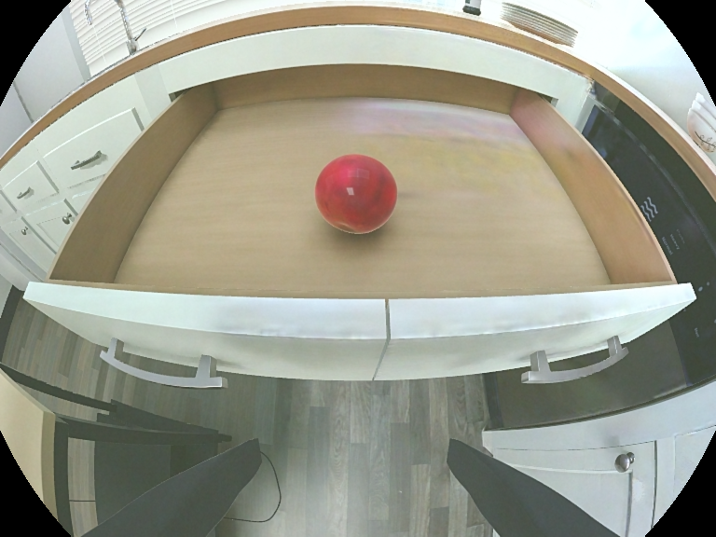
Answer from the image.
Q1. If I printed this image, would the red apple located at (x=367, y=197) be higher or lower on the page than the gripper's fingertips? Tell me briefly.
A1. The red apple located at (x=367, y=197) is higher in the image.

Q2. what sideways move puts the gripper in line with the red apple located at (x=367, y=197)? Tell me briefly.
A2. Approximately 0.4 inches right.

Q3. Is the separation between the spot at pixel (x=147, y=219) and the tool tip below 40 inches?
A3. Yes

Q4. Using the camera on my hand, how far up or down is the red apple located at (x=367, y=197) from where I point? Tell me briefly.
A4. 5.9 inches up relative to the gripper axis.

